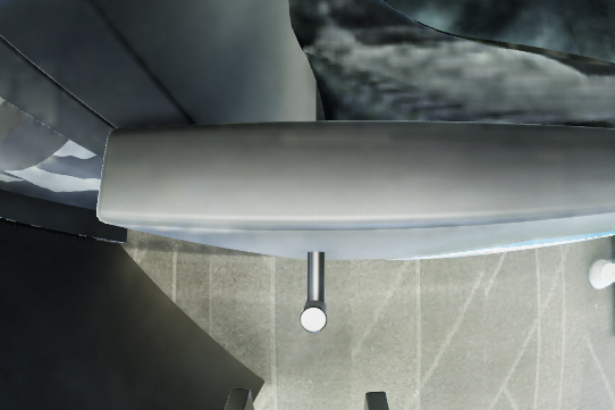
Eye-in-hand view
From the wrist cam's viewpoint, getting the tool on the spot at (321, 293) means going up.
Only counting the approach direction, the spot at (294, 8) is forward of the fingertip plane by twenty-five millimetres.
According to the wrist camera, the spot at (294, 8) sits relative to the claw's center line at one hundred forty-three millimetres up.
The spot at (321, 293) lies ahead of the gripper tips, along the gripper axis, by sixty millimetres.
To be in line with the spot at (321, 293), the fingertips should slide four millimetres right.
